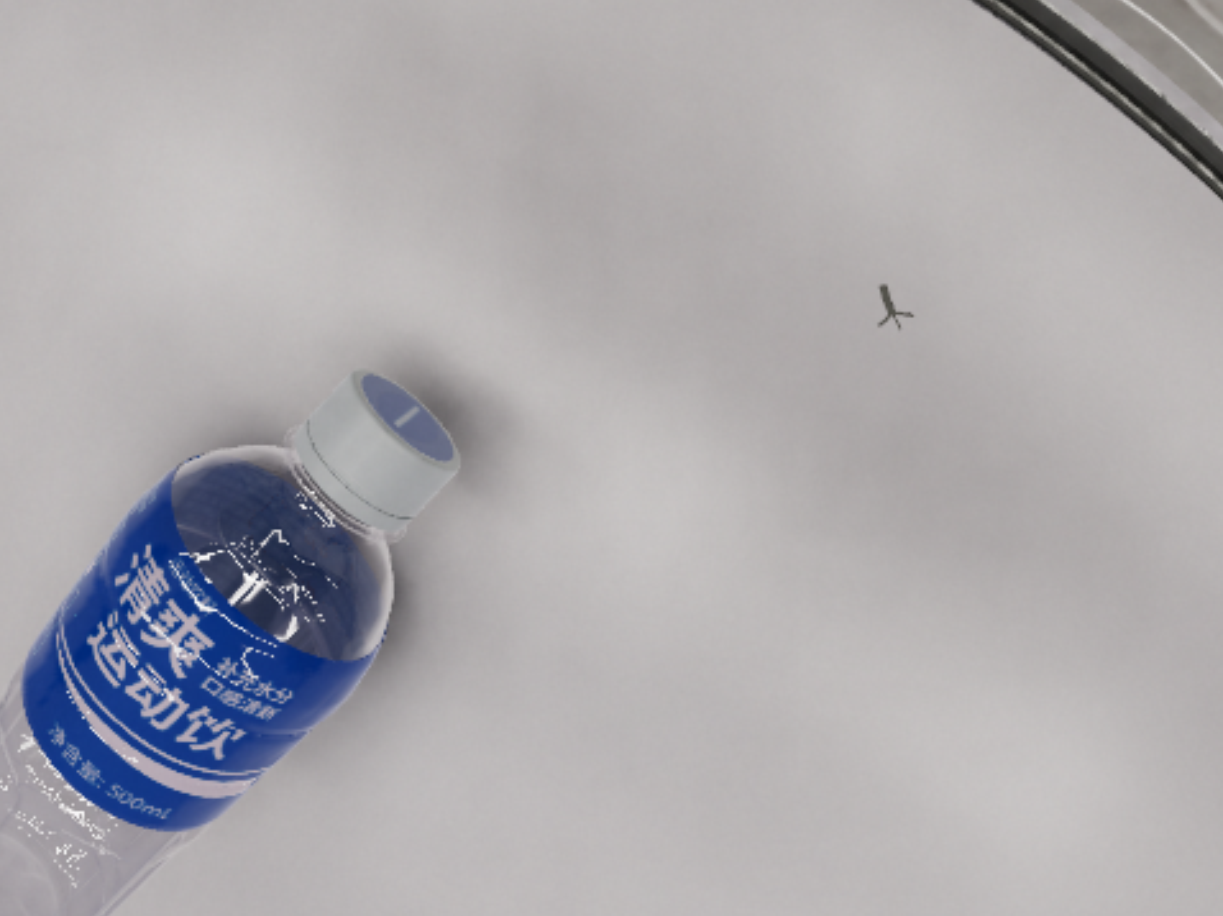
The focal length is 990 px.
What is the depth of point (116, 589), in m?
0.197
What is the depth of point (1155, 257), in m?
0.175
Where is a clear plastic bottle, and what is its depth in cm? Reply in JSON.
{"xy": [116, 745], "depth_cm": 20.5}
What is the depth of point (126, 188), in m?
0.242
